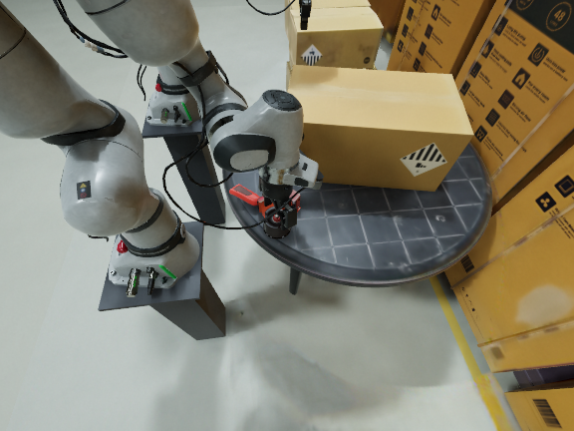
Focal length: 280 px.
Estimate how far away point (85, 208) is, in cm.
37.7
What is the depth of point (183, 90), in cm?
96.2
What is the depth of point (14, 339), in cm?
127.2
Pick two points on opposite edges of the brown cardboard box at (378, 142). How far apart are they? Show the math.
Physical span ≈ 36.2 cm
Edge pixels: (376, 186), (383, 69)
Apparent span = √((383 - 376)² + (186 - 69)²) = 117 px
